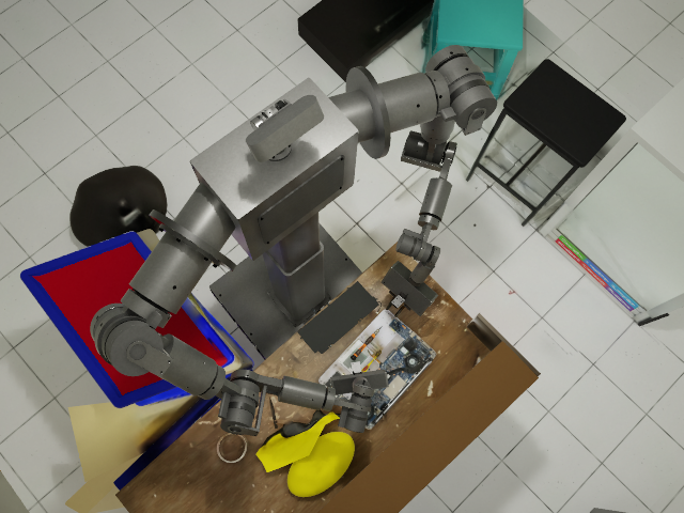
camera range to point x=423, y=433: 1.98 m
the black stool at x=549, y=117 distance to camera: 2.71 m
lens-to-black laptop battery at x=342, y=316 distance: 2.25 m
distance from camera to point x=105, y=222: 2.96 m
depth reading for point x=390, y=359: 2.20 m
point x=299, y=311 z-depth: 2.49 m
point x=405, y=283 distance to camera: 2.03 m
